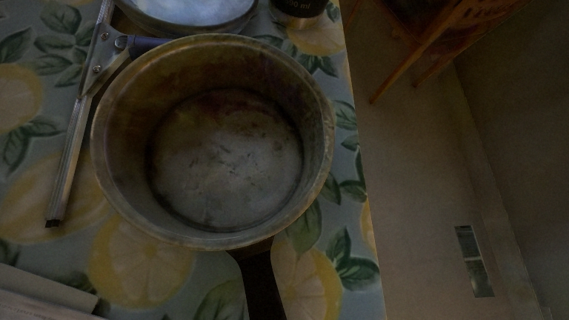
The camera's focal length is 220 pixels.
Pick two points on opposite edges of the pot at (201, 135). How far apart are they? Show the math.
Actual size ≈ 15.1 cm
Edges: (90, 132), (315, 197)
Size in the image = √((315 - 90)² + (197 - 132)²) = 234 px
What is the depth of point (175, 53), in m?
0.18
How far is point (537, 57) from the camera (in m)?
0.88
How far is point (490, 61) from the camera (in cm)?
105.3
